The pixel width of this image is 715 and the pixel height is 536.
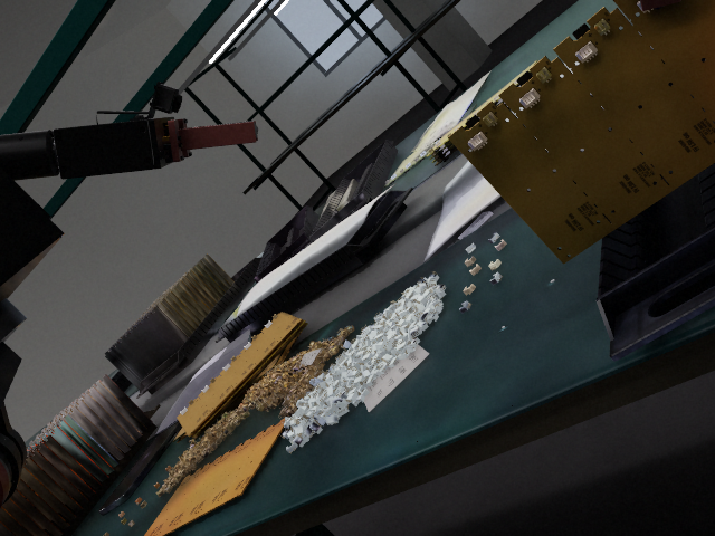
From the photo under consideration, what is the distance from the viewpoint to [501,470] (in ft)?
7.029

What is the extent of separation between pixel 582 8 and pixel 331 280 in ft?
2.352

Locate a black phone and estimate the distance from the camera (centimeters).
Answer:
(148, 462), 121.3 centimeters

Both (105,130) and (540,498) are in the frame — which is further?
(540,498)

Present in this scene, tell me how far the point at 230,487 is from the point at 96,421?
61.5cm

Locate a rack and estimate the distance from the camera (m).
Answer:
[303,285], 1.313 m

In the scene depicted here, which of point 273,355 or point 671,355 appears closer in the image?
point 671,355

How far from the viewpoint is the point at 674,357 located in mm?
469

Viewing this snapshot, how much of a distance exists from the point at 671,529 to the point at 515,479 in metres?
0.560

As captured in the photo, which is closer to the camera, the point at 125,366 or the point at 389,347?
the point at 389,347

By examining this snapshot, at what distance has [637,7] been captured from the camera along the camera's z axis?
1.522 feet

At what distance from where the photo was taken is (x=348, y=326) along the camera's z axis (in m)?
0.977

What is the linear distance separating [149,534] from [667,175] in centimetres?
67.0

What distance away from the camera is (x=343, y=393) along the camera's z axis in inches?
30.42

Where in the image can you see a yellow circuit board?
(192,501)

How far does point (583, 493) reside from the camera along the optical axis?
1.812 metres

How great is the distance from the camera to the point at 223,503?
31.80 inches

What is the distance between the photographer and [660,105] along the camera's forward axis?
1.591ft

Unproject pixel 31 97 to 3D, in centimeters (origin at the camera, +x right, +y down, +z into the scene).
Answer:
(-38.0, -19.9, 101.4)

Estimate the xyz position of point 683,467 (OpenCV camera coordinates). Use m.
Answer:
(0.617, 0.378, 1.638)
